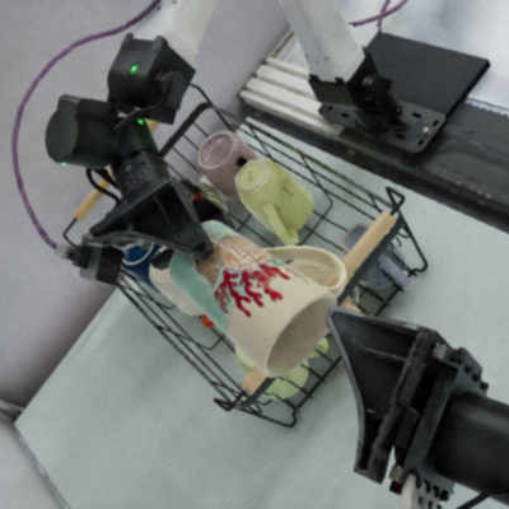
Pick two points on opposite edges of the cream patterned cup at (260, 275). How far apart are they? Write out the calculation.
Actual size ~ 15.4 cm
Edge pixels: (206, 221), (323, 338)
Apparent size = sqrt((323 - 206)**2 + (338 - 221)**2) = 165 px
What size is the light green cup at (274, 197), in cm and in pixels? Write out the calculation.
Actual size ~ 12.9 cm
Edge pixels: (241, 168), (304, 223)
Apparent size = sqrt((304 - 241)**2 + (223 - 168)**2) = 84 px
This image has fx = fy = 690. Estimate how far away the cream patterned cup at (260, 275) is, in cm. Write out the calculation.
Distance = focal length * actual size / apparent size = 690 * 15.4 / 165 = 64.4 cm
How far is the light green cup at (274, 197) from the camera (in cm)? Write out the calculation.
Distance = focal length * actual size / apparent size = 690 * 12.9 / 84 = 106.0 cm
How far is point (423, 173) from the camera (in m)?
0.997
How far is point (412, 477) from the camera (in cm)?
41.3
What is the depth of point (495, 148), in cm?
94.1
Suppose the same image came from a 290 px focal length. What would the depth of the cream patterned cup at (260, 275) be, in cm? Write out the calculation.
Distance = focal length * actual size / apparent size = 290 * 15.4 / 165 = 27.1 cm
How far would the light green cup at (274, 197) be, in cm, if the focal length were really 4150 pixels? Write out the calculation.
Distance = focal length * actual size / apparent size = 4150 * 12.9 / 84 = 637.3 cm
